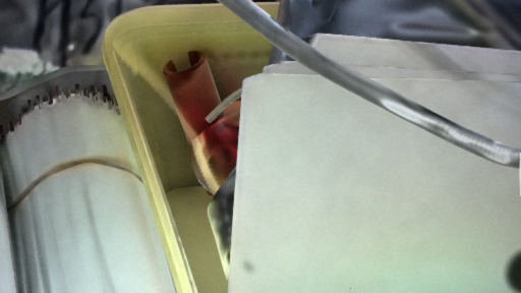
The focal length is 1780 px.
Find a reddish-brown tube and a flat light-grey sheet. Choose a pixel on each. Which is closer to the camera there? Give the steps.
Reddish-brown tube: pixel (189, 92), depth ≈ 61.9 cm
Flat light-grey sheet: pixel (418, 71), depth ≈ 51.7 cm
Comparison: 51.7 < 61.9
Closer to the camera: flat light-grey sheet
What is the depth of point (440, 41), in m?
0.545
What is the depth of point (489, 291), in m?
0.536
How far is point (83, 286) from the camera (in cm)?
55.7
